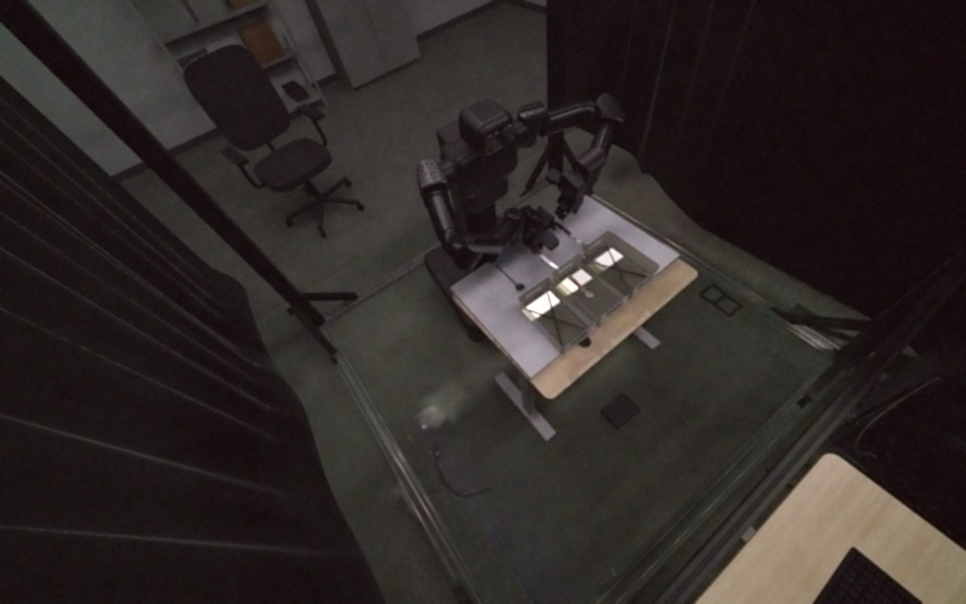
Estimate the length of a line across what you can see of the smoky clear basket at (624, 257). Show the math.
Physical size ≈ 27.2 cm
Edge pixels: (597, 237), (647, 284)
Size in the image = √((647 − 597)² + (284 − 237)²) = 69 px
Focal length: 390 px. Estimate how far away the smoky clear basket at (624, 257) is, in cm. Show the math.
Distance from the camera = focal length × physical size / size in the image = 390 × 27.2 / 69 = 153.7 cm
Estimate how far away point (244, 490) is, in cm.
123.0
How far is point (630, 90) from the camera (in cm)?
263.0
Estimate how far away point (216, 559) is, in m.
0.873
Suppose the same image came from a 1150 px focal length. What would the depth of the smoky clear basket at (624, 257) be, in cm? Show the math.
Distance from the camera = focal length × physical size / size in the image = 1150 × 27.2 / 69 = 453.3 cm
